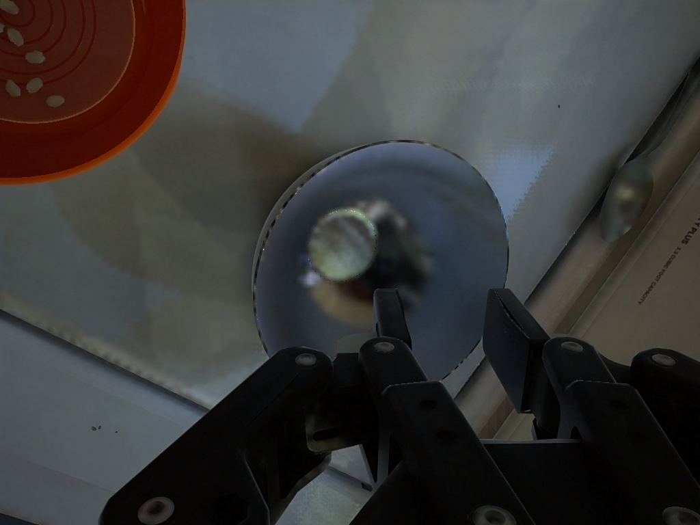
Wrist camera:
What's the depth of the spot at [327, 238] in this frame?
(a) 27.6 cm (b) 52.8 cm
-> a
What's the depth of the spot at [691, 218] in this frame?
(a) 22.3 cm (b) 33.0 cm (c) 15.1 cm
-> b
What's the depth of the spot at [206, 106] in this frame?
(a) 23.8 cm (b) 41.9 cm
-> a
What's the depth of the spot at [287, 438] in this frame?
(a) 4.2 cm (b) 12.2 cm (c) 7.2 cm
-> b
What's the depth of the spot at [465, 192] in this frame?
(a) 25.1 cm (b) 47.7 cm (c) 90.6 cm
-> a
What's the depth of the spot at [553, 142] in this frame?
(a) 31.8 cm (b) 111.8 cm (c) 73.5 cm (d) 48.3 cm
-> a
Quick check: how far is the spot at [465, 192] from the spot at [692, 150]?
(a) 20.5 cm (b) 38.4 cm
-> a
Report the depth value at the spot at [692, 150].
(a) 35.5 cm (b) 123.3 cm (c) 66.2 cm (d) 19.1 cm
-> a
